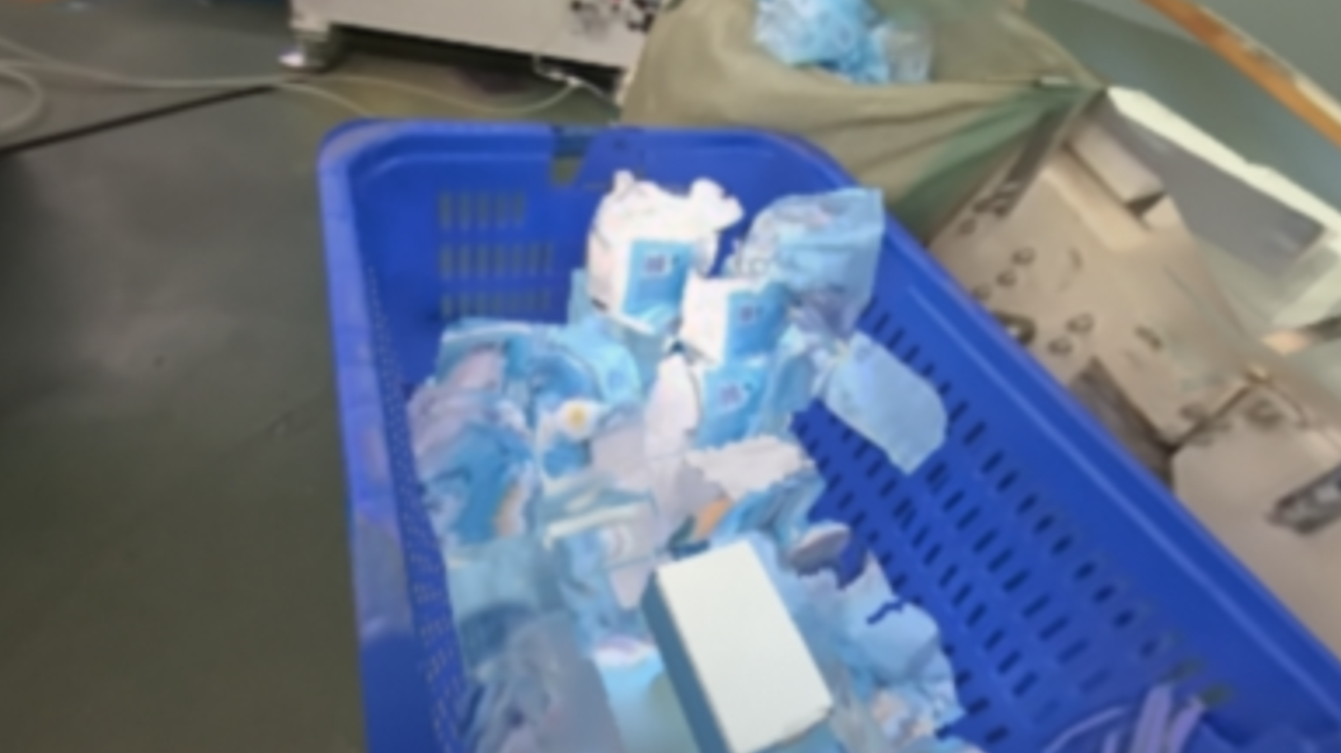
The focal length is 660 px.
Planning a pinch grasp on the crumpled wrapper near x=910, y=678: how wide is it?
Close to 0.078 m.
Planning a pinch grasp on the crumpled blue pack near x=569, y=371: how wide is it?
Close to 0.100 m.
